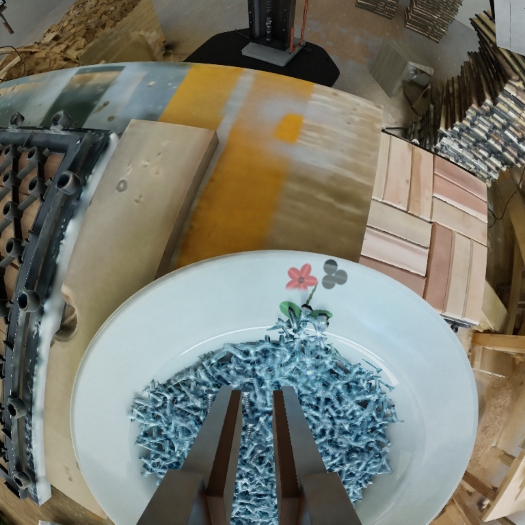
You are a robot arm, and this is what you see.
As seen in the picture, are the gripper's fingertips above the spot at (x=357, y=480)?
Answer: yes
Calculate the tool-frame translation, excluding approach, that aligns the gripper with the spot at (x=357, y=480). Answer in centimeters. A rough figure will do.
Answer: right: 6 and down: 8
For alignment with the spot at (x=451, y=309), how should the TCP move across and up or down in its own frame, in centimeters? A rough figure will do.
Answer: right: 31 and down: 2
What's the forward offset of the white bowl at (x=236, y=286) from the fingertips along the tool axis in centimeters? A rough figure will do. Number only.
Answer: 3
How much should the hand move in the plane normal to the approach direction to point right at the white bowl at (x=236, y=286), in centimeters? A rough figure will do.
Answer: left: 1 and up: 4
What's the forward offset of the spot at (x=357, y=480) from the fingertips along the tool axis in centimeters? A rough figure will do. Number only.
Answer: 3
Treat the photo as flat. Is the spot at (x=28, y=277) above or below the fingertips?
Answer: above
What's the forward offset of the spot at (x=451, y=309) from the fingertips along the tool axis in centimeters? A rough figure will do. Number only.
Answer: 27
